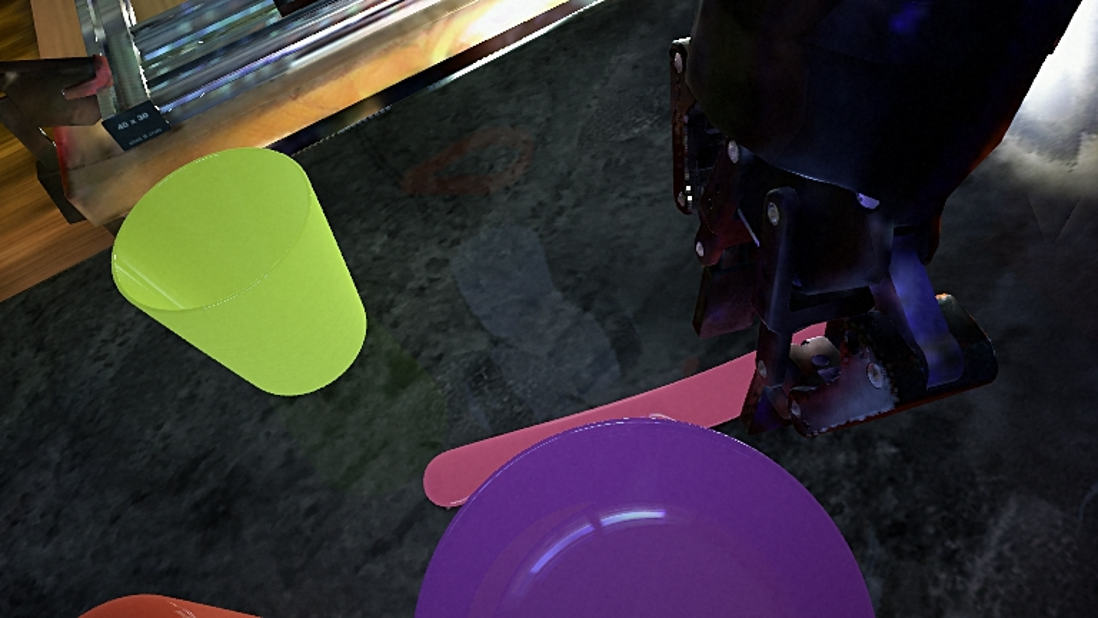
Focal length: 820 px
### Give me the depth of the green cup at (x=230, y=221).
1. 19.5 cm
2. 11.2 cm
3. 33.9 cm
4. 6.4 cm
3. 33.9 cm

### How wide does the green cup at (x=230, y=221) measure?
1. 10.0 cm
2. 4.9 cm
1. 10.0 cm

